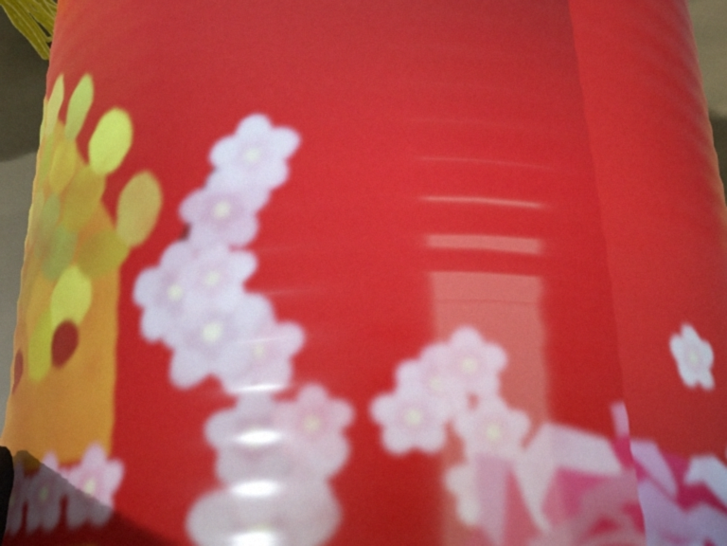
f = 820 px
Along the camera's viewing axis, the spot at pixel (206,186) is 8.5 cm out.
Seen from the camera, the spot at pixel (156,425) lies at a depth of 7.8 cm.
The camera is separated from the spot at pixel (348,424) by 7.3 cm.
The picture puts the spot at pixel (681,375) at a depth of 8.3 cm.
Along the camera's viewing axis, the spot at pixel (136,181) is 9.0 cm out.
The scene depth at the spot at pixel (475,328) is 7.6 cm.
